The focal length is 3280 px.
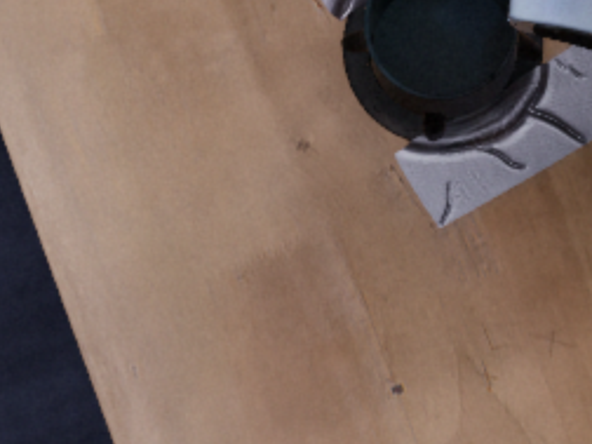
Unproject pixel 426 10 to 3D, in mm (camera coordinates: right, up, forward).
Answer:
(69, 112, 1740)

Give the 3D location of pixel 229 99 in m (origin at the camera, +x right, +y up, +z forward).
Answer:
(-0.036, 0.065, 1.741)

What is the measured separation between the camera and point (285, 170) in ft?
5.689

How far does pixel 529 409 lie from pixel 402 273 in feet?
0.319

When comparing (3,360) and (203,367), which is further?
(3,360)

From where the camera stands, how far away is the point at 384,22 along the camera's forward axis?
5.709ft

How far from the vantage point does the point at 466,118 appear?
172.3cm

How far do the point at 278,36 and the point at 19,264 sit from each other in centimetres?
89.6

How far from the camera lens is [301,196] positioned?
5.680ft

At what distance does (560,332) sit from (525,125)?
11.1 cm

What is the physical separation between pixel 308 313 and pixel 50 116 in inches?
6.85

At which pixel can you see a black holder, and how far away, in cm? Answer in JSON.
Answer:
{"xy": [449, 97], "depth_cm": 166.9}

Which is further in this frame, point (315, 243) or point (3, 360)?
point (3, 360)

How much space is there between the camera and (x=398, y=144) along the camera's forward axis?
173.4 centimetres

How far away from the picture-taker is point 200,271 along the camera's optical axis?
1727mm

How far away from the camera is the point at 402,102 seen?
170.9 cm

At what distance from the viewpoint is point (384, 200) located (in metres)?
1.729
